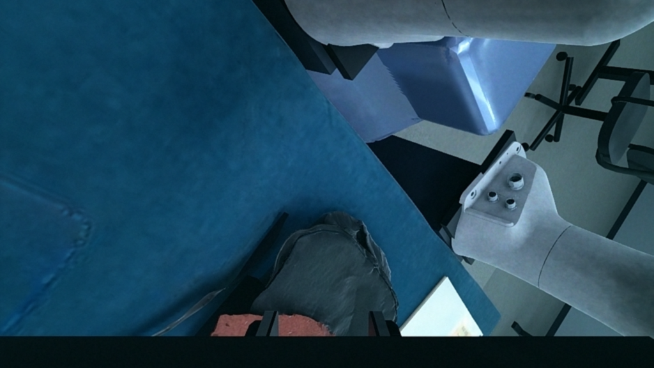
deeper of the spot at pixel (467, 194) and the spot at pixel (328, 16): the spot at pixel (467, 194)
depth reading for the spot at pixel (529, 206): 56.8 cm
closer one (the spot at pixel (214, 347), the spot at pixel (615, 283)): the spot at pixel (214, 347)
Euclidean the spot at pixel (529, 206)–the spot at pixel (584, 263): 10.8 cm
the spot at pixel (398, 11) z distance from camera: 24.2 cm
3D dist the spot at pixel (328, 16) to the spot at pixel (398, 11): 6.8 cm
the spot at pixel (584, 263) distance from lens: 49.5 cm
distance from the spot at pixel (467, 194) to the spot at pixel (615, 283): 21.8 cm
